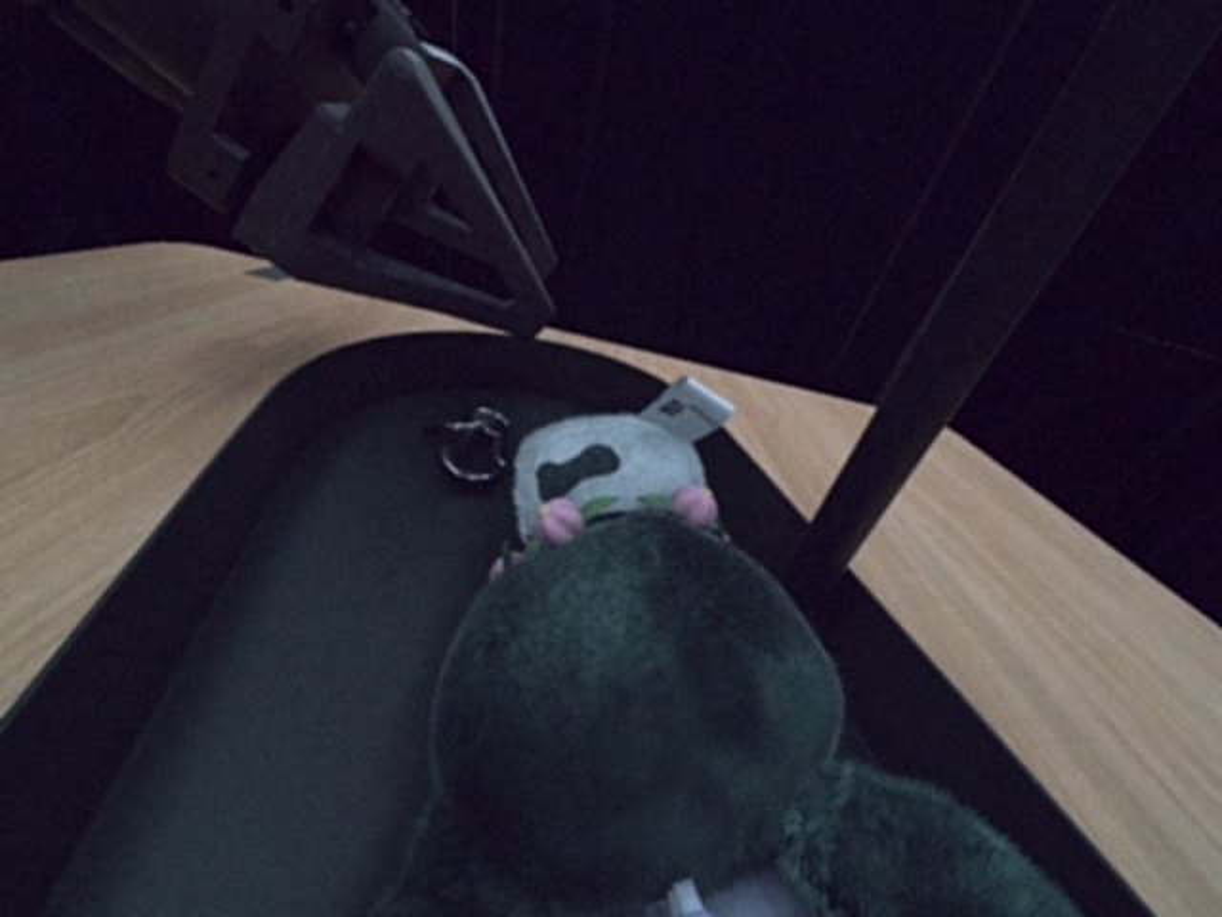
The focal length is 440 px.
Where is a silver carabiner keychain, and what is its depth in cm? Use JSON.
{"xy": [480, 419], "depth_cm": 18.2}
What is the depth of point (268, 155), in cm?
14.1
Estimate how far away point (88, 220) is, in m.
0.876
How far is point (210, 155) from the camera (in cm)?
11.2
